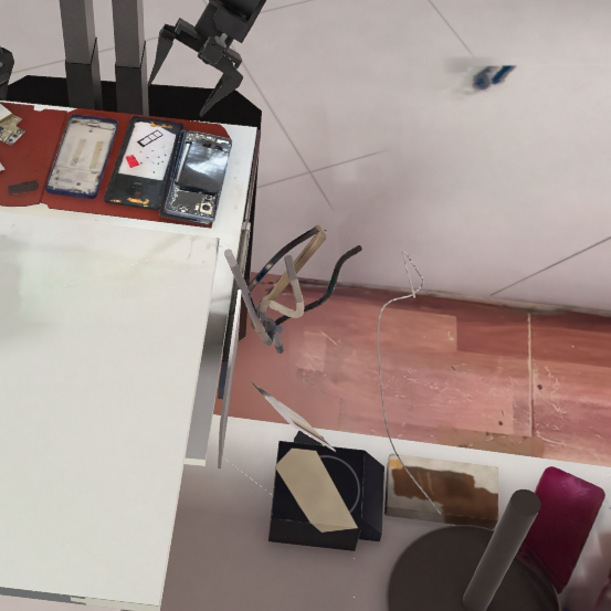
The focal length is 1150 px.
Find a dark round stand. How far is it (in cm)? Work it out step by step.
Pixel: (483, 608)
Endpoints: (389, 573), (544, 573)
Size in the image = 544 - 389 = 155 px
True size ≈ 22.4 cm
Distance from the camera = focal length × true size / size in the image = 1150 × 22.4 / 155 = 166.2 cm
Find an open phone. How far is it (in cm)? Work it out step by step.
Pixel: (199, 185)
Endpoints: (168, 171), (223, 183)
Size in the image = √((223 - 168)² + (183 - 171)²) = 56 px
True size ≈ 8.4 cm
Distance from the camera = focal length × true size / size in the image = 1150 × 8.4 / 56 = 172.5 cm
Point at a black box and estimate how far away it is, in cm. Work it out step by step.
Pixel: (330, 511)
Endpoints: (272, 491), (383, 503)
Size in the image = √((383 - 272)² + (503 - 491)²) = 112 px
True size ≈ 17.1 cm
Distance from the camera = focal length × true size / size in the image = 1150 × 17.1 / 112 = 175.6 cm
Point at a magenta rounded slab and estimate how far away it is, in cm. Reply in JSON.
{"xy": [567, 499], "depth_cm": 170.1}
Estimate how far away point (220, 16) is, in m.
1.58
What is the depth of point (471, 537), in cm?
167.6
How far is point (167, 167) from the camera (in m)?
1.72
